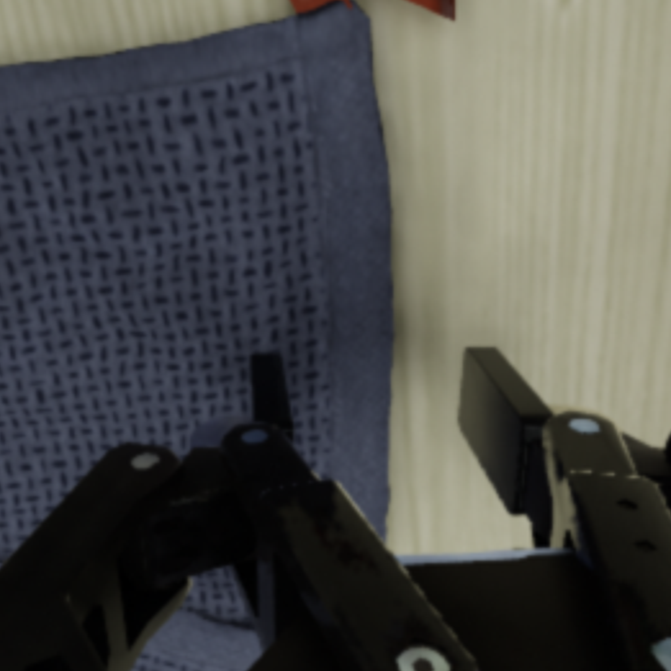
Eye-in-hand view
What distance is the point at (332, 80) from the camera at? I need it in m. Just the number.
0.158
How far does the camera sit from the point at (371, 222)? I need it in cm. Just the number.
17.0
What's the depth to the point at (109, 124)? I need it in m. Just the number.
0.154
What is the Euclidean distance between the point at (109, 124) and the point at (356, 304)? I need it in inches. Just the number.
2.7
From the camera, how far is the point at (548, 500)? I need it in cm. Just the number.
13.1
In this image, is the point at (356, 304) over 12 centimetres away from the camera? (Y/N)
Y.
